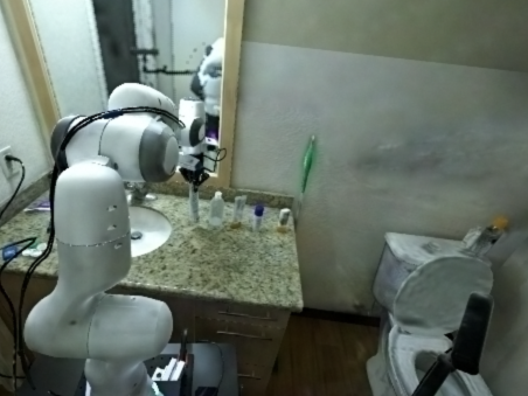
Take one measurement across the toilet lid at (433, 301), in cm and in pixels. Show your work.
Physical size ≈ 46.2 cm
Endpoints: (407, 331), (472, 257)
Apparent size = √((472 − 407)² + (331 − 257)²) = 98 px
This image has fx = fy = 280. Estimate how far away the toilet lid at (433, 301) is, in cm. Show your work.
Distance from the camera = focal length × physical size ÷ apparent size = 280 × 46.2 ÷ 98 = 132.0 cm
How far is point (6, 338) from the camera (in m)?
1.220
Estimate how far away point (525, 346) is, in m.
1.295
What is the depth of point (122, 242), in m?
0.447
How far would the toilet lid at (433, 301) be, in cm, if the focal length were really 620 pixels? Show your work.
Distance from the camera = focal length × physical size ÷ apparent size = 620 × 46.2 ÷ 98 = 292.3 cm
